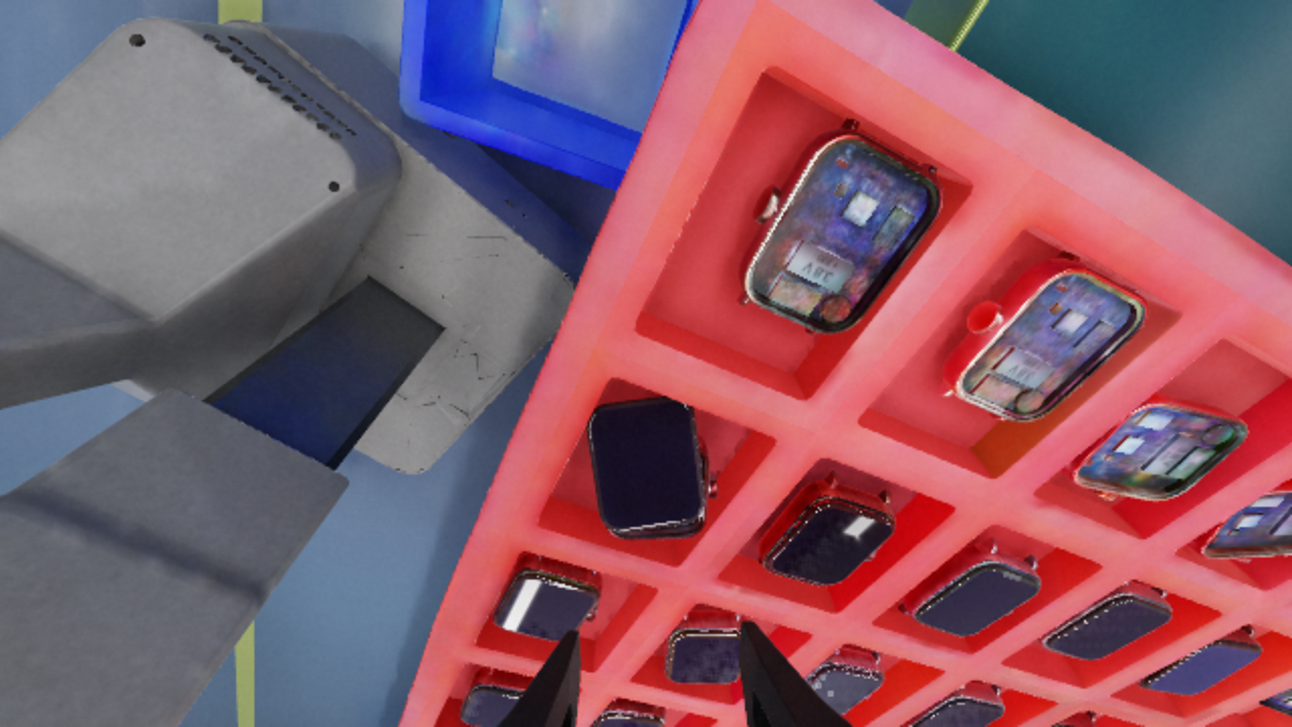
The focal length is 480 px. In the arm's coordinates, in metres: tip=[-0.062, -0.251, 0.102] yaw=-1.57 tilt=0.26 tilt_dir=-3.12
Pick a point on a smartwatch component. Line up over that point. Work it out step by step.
Smartwatch component: at (638, 471)
Where the gripper would land: (655, 519)
Error right in the picture ~ -0.005 m
Error up in the picture ~ 0.022 m
Picture right, in the arm's axes = (cos(yaw), sin(yaw)) = (cos(-1.57), sin(-1.57)) = (0.001, -1.000)
Picture up, in the arm's axes = (-sin(yaw), cos(yaw)) = (1.000, 0.001)
Move = error right * picture right + error up * picture up = -0.005 * (0.001, -1.000) + 0.022 * (1.000, 0.001) = (0.022, 0.005) m
New position = tip + move = (-0.062, -0.251) + (0.022, 0.005) = (-0.040, -0.246) m
Distance to move = sqrt(0.022**2 + 0.005**2) = 0.023 m
Lined up already (within 0.02 m)? 0.023 >= 0.02, so no
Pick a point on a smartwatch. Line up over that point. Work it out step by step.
Smartwatch: at (828, 552)
Where the gripper would land: (655, 519)
Error right in the picture ~ 0.062 m
Error up in the picture ~ -0.022 m
Picture right, in the arm's axes = (cos(yaw), sin(yaw)) = (cos(-1.57), sin(-1.57)) = (0.001, -1.000)
Picture up, in the arm's axes = (-sin(yaw), cos(yaw)) = (1.000, 0.001)
Move = error right * picture right + error up * picture up = 0.062 * (0.001, -1.000) + (-0.022) * (1.000, 0.001) = (-0.022, -0.062) m
New position = tip + move = (-0.062, -0.251) + (-0.022, -0.062) = (-0.084, -0.313) m
Distance to move = sqrt((-0.022)**2 + (-0.062)**2) = 0.066 m
Lined up already (within 0.02 m)? 0.066 >= 0.02, so no
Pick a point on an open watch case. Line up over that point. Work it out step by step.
Open watch case: at (1153, 461)
Where the gripper would land: (655, 519)
Error right in the picture ~ 0.161 m
Error up in the picture ~ 0.017 m
Picture right, in the arm's axes = (cos(yaw), sin(yaw)) = (cos(-1.57), sin(-1.57)) = (0.001, -1.000)
Picture up, in the arm's axes = (-sin(yaw), cos(yaw)) = (1.000, 0.001)
Move = error right * picture right + error up * picture up = 0.161 * (0.001, -1.000) + 0.017 * (1.000, 0.001) = (0.017, -0.161) m
New position = tip + move = (-0.062, -0.251) + (0.017, -0.161) = (-0.045, -0.412) m
Distance to move = sqrt(0.017**2 + (-0.161)**2) = 0.162 m
Lined up already (within 0.02 m)? 0.162 >= 0.02, so no
